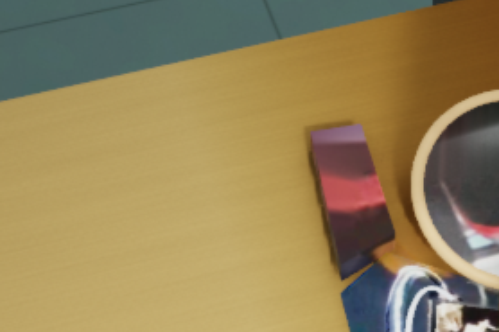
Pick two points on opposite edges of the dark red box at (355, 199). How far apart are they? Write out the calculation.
Real size: about 4.5 cm
Edges: (325, 206), (382, 193)
Size in the image = sqrt((382 - 325)^2 + (206 - 193)^2) = 58 px
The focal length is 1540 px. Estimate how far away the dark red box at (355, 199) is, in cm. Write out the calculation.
Distance = focal length * real size / size in the image = 1540 * 4.5 / 58 = 119.5 cm
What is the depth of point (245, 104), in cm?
127.5
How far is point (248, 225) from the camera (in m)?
1.19
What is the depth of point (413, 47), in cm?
132.8
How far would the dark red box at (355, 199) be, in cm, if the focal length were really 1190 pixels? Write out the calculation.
Distance = focal length * real size / size in the image = 1190 * 4.5 / 58 = 92.3 cm
